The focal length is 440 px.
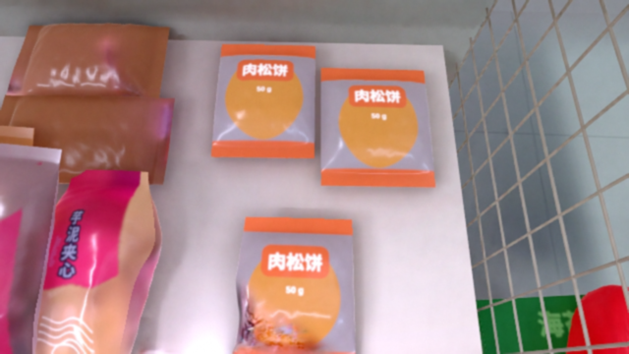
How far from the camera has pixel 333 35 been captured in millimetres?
543

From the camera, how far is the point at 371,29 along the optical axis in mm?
533

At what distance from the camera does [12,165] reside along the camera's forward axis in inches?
14.70

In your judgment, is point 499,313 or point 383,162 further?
point 499,313

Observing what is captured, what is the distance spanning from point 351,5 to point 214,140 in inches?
8.41

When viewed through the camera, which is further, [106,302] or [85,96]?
[85,96]

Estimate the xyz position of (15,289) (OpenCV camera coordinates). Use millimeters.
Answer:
(-232, 87, 343)

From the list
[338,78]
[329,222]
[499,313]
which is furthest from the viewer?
[499,313]

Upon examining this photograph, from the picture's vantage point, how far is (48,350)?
0.37 meters

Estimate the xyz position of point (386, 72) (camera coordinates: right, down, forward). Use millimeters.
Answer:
(84, -121, 513)

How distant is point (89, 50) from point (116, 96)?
6.0cm

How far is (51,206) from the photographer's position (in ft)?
1.22

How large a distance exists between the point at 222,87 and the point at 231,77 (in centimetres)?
1.5

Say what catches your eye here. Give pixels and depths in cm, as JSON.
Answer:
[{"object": "orange snack bag", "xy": [269, 124], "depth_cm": 46.8}]

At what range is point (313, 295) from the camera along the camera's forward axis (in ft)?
1.30

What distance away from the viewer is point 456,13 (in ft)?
1.66

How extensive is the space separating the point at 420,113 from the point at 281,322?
0.26 m

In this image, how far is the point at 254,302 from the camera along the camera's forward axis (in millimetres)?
385
